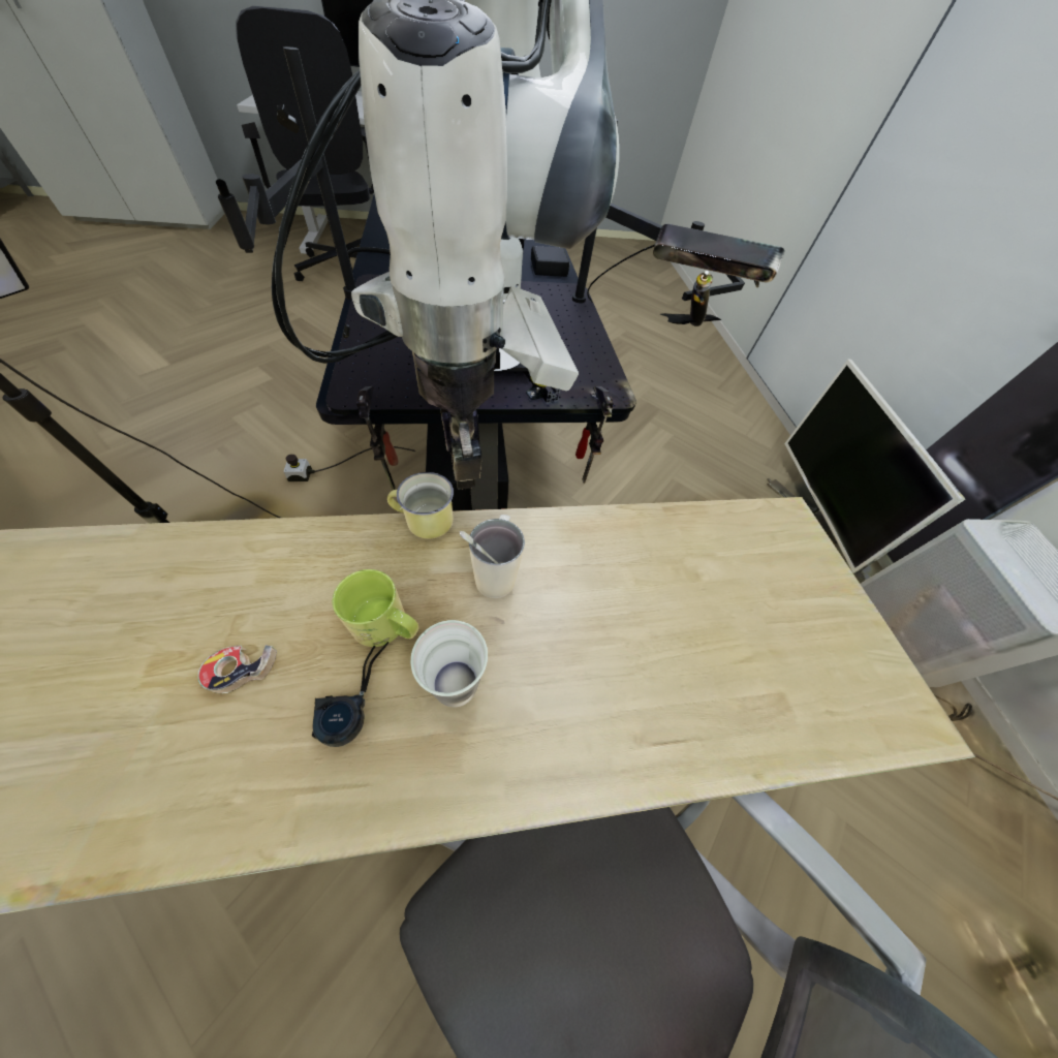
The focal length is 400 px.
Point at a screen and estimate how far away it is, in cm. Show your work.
Location: (846, 476)
Edge pixels: (812, 495), (908, 428)
Size in pixels = sqrt((908 - 812)**2 + (495 - 428)**2) = 117 px
Physical size ~ 44.0 cm
Distance from the camera = focal length * physical size / size in pixels = 400 * 44.0 / 117 = 150.4 cm
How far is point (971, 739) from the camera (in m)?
1.284
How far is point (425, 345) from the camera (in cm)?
31.7
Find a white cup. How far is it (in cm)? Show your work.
Location: (488, 572)
Edge pixels: (471, 561), (522, 552)
Size in pixels = sqrt((522 - 471)**2 + (561 - 552)**2) = 52 px
Physical size ~ 7.8 cm
Distance from the camera = focal length * physical size / size in pixels = 400 * 7.8 / 52 = 60.0 cm
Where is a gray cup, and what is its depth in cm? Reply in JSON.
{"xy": [443, 674], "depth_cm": 59.3}
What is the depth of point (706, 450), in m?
1.983
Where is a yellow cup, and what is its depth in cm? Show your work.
Location: (419, 497)
Edge pixels: (407, 477), (449, 530)
Size in pixels = sqrt((449 - 407)**2 + (530 - 477)**2) = 68 px
Physical size ~ 12.0 cm
Distance from the camera = focal length * physical size / size in pixels = 400 * 12.0 / 68 = 70.6 cm
